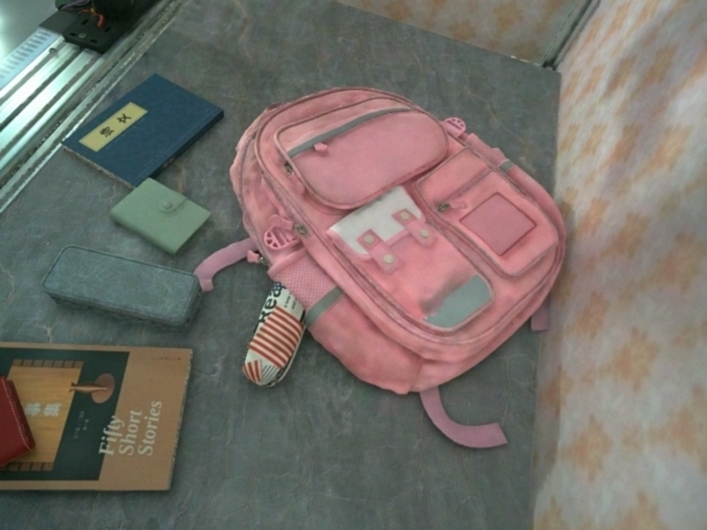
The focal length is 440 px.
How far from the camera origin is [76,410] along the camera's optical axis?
44.2cm

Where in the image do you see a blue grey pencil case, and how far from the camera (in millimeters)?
[146,300], 487 millimeters

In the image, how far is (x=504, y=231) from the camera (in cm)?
57.6

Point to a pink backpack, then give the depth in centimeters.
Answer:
(446,259), 54.2 centimeters

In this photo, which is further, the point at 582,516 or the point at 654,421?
the point at 582,516

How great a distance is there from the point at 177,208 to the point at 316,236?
0.194 metres

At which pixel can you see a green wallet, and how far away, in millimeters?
(165, 220), 563 millimeters

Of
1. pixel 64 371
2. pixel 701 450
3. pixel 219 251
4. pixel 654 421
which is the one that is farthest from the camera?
pixel 219 251

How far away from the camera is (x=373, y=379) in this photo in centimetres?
49.9

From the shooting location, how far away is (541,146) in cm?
75.6

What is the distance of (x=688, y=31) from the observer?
492mm

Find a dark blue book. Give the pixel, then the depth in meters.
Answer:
(113,143), 0.611 meters

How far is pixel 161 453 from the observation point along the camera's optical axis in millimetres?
435

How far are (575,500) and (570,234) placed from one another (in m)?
0.338

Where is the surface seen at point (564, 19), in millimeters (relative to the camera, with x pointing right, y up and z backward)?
(407, 472, -856)

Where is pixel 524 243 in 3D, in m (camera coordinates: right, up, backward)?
(0.219, 0.028, -0.570)

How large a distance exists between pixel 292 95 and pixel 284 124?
16.1cm

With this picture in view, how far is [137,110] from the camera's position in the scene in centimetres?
64.5

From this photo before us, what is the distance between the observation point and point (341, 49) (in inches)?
31.68

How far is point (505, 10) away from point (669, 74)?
1.571 feet

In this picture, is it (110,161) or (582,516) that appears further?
(110,161)
